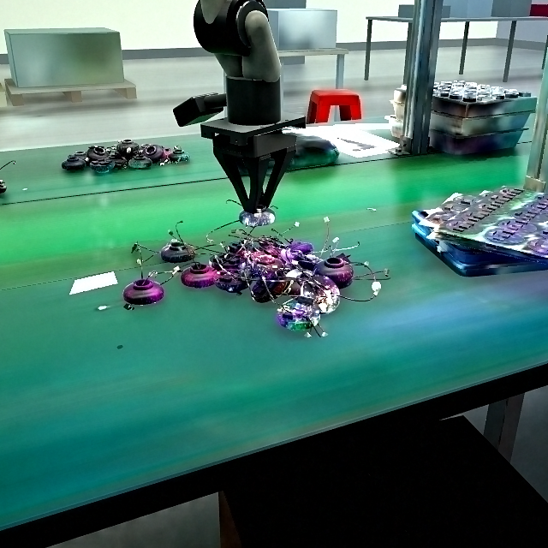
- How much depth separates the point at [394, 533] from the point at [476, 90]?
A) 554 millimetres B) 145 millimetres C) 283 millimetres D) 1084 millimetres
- A) 554 millimetres
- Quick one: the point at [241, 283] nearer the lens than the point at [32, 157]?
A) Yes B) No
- A) Yes
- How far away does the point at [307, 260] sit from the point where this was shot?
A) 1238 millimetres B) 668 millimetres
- B) 668 millimetres
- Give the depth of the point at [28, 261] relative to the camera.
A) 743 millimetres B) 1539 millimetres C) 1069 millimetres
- A) 743 millimetres
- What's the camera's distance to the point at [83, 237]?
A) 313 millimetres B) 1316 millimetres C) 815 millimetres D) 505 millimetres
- C) 815 millimetres
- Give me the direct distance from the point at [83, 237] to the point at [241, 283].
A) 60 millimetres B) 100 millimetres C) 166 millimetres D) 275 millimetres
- D) 275 millimetres
